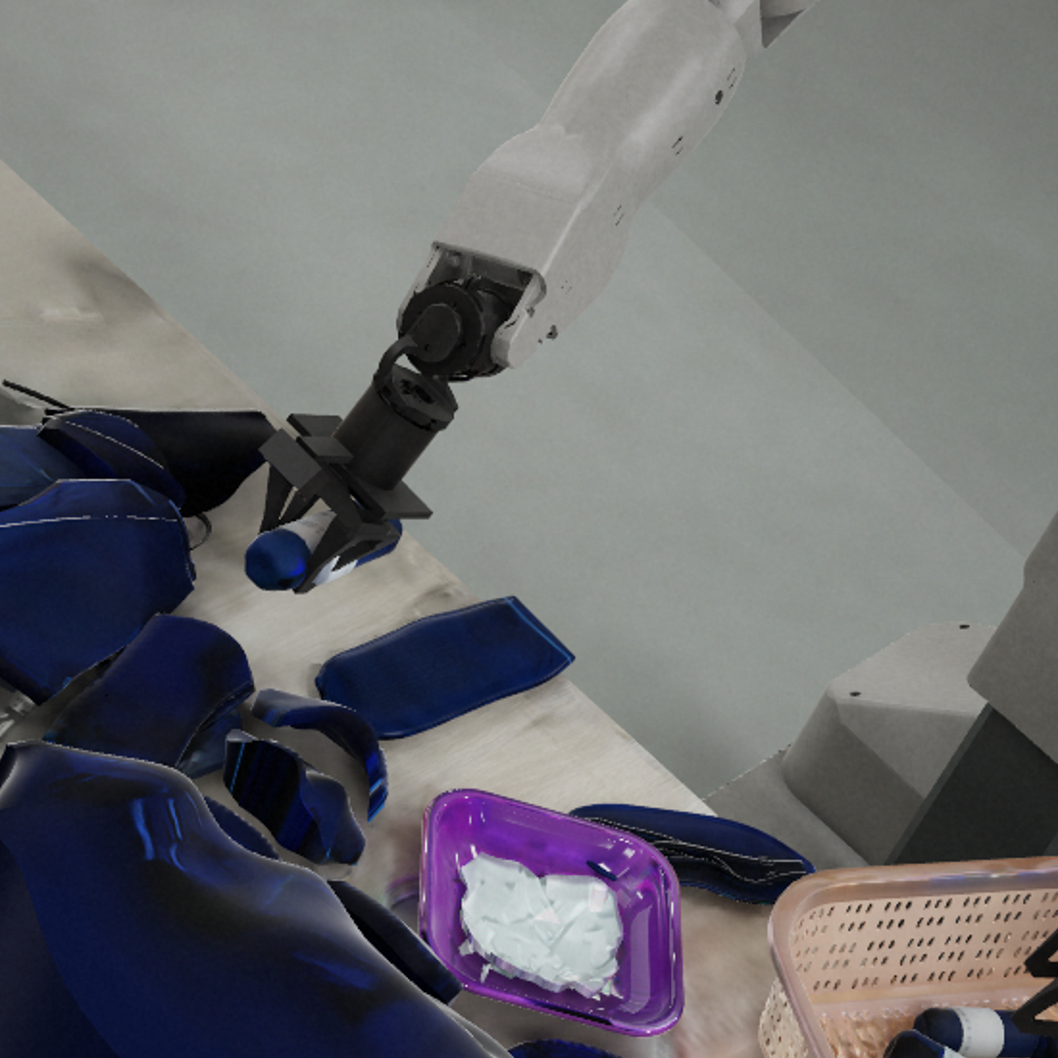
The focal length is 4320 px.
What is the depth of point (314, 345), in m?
4.565
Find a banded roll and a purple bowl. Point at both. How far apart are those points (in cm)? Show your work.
Banded roll: at (287, 545), depth: about 297.7 cm
Purple bowl: at (624, 1010), depth: about 291.9 cm
Offset across the image: about 38.9 cm
Depth offset = 297.7 - 291.9 = 5.8 cm
Straight-line distance = sqrt(offset across the image^2 + depth offset^2) = sqrt(38.9^2 + 5.8^2) = 39.3 cm
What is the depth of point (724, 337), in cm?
484.1
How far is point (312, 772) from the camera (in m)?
2.925
